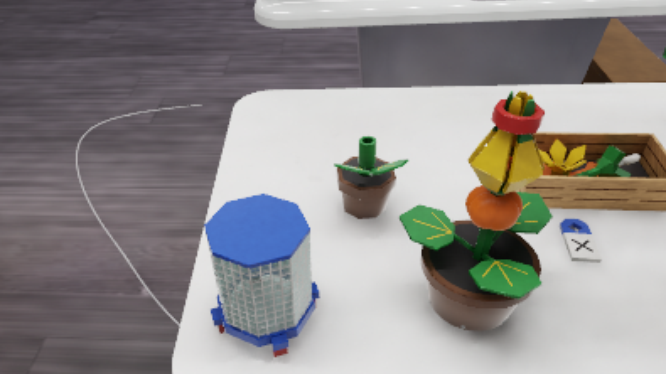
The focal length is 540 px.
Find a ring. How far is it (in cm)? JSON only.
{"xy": [518, 125], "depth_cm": 31.3}
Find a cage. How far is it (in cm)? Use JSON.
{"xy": [245, 260], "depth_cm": 34.6}
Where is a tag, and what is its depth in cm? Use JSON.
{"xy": [580, 246], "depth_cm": 47.0}
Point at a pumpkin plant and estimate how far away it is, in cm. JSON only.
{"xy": [504, 273], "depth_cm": 36.1}
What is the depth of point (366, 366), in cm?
39.6
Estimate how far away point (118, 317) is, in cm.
129.3
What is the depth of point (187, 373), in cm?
39.9
